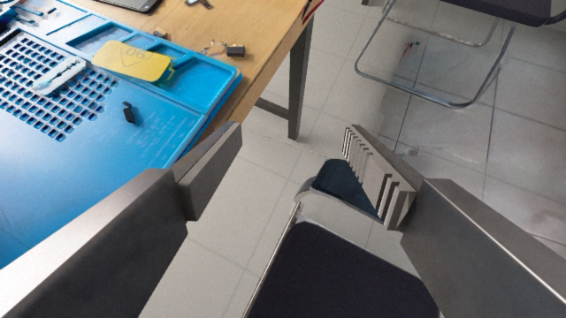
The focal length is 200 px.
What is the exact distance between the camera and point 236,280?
76.6 centimetres

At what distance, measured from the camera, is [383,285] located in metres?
0.361

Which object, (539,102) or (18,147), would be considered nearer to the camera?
(18,147)

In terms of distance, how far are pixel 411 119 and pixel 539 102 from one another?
2.261 ft

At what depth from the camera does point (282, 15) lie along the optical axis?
20.0 centimetres

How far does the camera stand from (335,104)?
104.9cm

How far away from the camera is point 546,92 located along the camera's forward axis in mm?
1065

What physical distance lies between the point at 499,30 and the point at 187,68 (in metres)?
1.895

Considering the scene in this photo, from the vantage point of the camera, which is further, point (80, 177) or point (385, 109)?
point (385, 109)

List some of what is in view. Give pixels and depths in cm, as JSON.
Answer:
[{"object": "razor blade", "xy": [43, 84], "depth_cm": 16.4}, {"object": "yellow card", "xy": [132, 56], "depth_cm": 17.0}]

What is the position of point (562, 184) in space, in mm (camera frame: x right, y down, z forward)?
(1226, 111, 887)

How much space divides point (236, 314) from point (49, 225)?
79.3cm

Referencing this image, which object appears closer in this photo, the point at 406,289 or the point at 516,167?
the point at 406,289

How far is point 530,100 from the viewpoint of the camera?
3.437 ft

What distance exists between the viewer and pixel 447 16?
50.55 inches

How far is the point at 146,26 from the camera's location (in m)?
0.197

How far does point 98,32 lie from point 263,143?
78.8cm

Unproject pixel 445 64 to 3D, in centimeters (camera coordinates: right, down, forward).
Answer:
(91.8, -53.8, 114.2)
